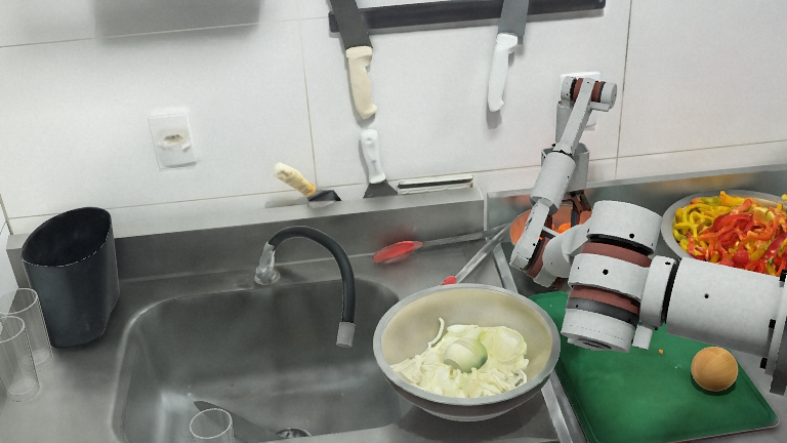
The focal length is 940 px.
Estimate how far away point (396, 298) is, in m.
1.838
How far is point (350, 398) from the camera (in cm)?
192.3
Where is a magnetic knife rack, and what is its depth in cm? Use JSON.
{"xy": [377, 22], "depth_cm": 171.5}
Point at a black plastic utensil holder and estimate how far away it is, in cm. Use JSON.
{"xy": [81, 263], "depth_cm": 168.1}
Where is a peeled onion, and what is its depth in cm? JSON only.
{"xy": [470, 357], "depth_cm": 154.8}
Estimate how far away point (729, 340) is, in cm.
105.5
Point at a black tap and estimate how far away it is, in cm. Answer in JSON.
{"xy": [323, 241], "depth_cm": 169.1}
